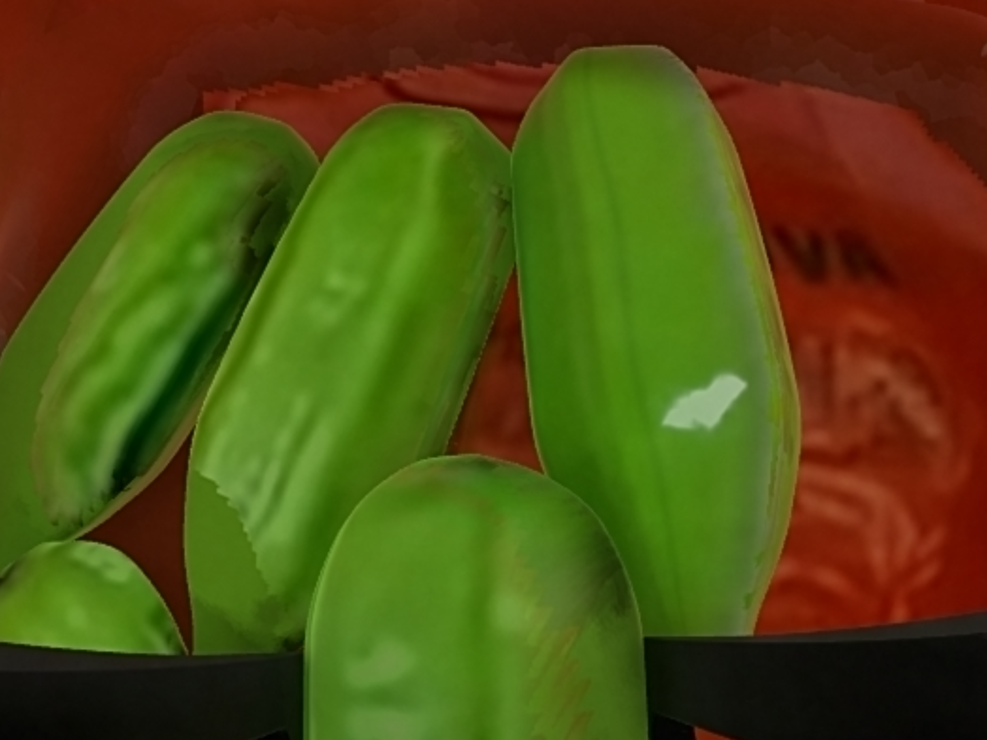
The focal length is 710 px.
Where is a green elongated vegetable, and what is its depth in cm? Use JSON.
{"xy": [703, 539], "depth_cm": 9.4}
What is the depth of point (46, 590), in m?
0.104
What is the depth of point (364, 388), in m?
0.112
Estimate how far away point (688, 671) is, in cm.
6.7
